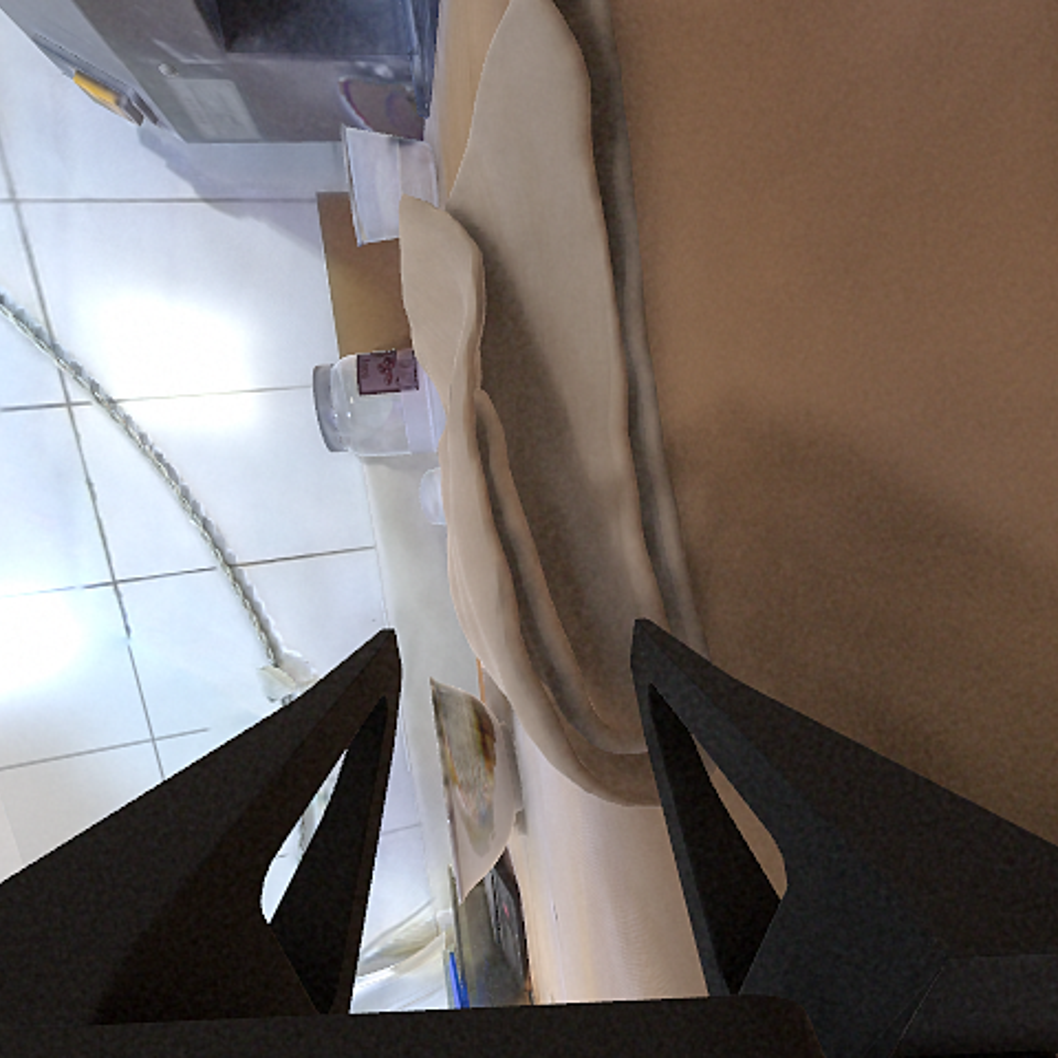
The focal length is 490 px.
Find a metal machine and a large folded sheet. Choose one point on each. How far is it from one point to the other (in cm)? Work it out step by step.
Metal machine: pixel (426, 23), depth ≈ 42.5 cm
Large folded sheet: pixel (521, 261), depth ≈ 19.5 cm
Difference in the image plane ≈ 33.8 cm
Depth difference = 42.5 − 19.5 = 23.0 cm
Total distance = √(difference in the image plane² + depth difference²) = √(33.8² + 23.0²) = 40.9 cm
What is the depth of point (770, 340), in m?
0.099
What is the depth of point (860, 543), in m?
0.085
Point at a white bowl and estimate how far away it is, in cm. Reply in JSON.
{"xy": [479, 779], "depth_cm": 47.1}
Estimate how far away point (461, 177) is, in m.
0.235
